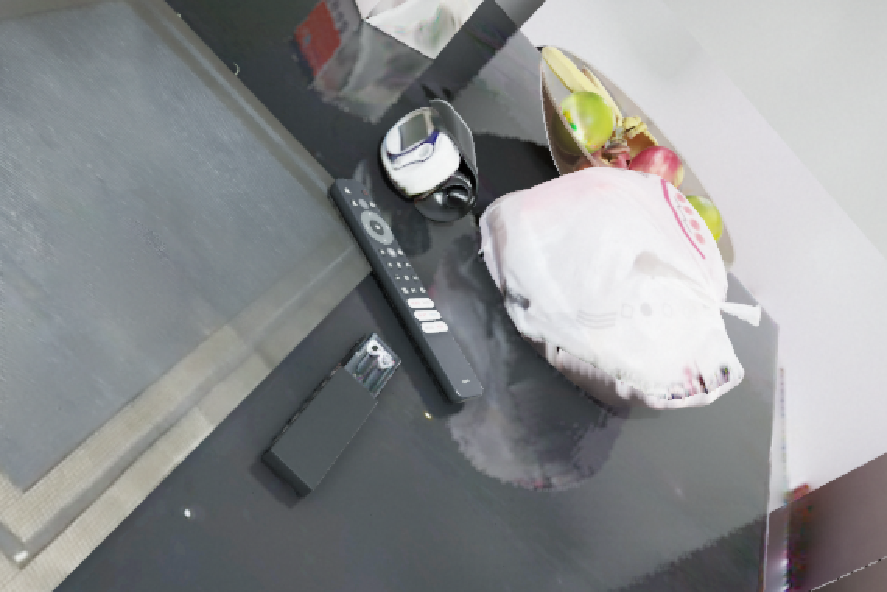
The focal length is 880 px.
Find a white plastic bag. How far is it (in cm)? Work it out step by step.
Pixel: (640, 251)
Edges: (547, 181), (698, 406)
Size in the image = √((698 - 547)² + (406 - 181)²) = 271 px
Actual size ≈ 23.8 cm
Depth = focal length × actual size / size in the image = 880 × 23.8 / 271 = 77.3 cm
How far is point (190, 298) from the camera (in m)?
0.533
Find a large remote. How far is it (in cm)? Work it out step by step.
Pixel: (388, 251)
Edges: (342, 179), (468, 400)
Size in the image = √((468 - 342)² + (400 - 179)²) = 254 px
Actual size ≈ 20.4 cm
Depth = focal length × actual size / size in the image = 880 × 20.4 / 254 = 70.7 cm
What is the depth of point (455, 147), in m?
0.766
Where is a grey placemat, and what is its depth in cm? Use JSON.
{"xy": [2, 362], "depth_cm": 42.2}
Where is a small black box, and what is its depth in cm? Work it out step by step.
Pixel: (316, 421)
Edges: (314, 394), (357, 430)
Size in the image = √((357 - 314)² + (430 - 394)²) = 56 px
Actual size ≈ 3.5 cm
Depth = focal length × actual size / size in the image = 880 × 3.5 / 56 = 55.0 cm
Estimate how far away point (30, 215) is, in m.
0.485
